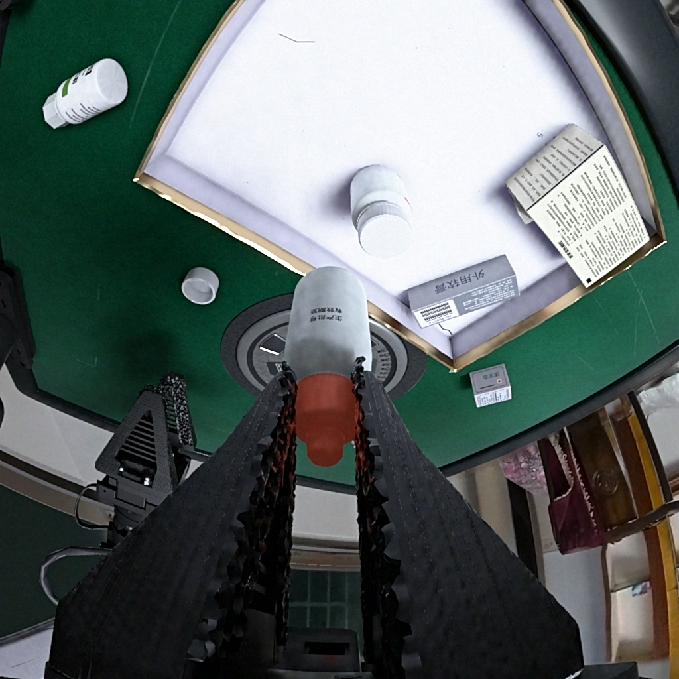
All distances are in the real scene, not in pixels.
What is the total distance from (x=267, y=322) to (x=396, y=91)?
9.09 inches

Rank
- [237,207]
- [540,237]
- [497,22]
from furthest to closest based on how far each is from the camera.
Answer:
1. [540,237]
2. [237,207]
3. [497,22]

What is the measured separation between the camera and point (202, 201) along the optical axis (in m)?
0.198

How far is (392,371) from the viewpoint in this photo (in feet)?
1.289

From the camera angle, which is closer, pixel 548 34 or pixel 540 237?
pixel 548 34

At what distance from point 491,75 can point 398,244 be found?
4.88 inches

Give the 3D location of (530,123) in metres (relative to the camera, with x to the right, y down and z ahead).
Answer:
(0.123, -0.140, 0.170)

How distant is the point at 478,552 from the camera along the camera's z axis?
0.116 ft

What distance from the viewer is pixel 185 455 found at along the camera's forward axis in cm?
31.6

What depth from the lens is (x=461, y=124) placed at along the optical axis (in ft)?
0.584

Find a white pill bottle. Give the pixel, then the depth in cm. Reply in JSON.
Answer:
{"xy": [78, 95], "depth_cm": 12.5}

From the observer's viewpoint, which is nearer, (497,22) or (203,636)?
(203,636)

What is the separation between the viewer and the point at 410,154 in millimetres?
198

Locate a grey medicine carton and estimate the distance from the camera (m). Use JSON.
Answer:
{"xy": [449, 300], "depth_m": 0.262}

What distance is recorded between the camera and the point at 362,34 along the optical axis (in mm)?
138

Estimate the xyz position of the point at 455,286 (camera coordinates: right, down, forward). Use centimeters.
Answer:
(9.2, -4.2, 26.4)

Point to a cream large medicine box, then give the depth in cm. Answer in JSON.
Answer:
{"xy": [589, 202], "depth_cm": 16.9}

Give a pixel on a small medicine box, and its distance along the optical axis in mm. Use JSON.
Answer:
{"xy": [490, 378], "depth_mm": 379}

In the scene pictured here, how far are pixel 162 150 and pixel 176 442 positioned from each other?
255 millimetres

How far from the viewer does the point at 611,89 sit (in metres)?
0.112

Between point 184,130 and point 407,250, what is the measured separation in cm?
18.4
